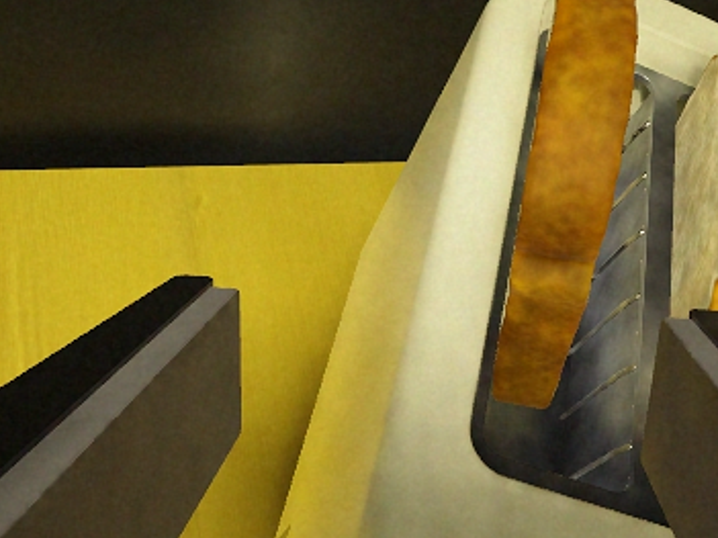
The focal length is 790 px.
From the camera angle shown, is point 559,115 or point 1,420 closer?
point 1,420

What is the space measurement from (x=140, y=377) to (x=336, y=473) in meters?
0.139

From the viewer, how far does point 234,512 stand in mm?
293

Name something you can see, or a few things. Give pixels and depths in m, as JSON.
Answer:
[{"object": "bread slice", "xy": [567, 111], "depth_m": 0.144}]

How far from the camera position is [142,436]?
0.061 meters

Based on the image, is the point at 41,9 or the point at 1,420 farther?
the point at 41,9

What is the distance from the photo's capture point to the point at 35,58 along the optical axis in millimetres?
283

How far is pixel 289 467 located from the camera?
0.306 metres

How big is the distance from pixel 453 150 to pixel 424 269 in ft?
0.121

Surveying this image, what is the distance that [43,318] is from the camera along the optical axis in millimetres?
314

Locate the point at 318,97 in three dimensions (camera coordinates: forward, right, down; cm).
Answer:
(34.8, -1.7, -7.4)

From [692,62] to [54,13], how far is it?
19.9cm

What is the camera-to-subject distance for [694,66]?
23.9cm

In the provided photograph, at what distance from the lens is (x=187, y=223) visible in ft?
1.146

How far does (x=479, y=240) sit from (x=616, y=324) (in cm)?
5.9

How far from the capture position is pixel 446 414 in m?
0.154

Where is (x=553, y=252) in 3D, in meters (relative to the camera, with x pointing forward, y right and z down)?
(0.155, 0.039, -0.003)
